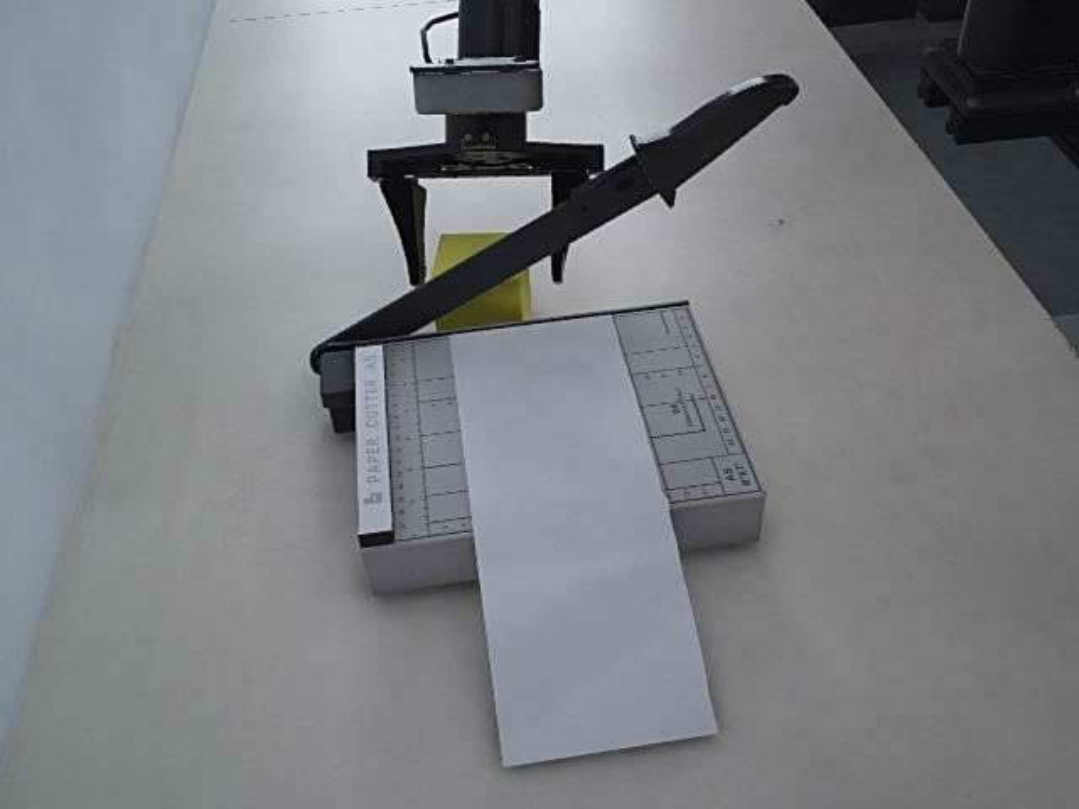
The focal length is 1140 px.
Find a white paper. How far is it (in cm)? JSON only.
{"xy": [520, 391], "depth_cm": 69.0}
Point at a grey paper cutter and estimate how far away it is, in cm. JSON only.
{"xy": [381, 390], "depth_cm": 68.5}
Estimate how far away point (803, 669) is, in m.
0.576
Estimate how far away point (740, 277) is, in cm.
84.1
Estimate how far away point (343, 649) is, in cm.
60.2
